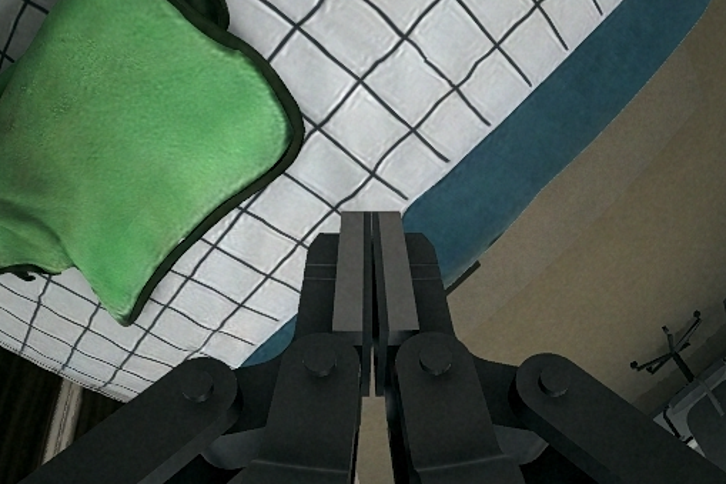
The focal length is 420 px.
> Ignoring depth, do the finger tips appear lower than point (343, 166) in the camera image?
yes
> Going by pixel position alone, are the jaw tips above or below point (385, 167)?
below
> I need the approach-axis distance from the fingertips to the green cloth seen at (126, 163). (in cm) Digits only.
12.3
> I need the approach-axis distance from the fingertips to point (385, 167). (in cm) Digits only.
16.5
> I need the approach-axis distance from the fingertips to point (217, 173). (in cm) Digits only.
14.5
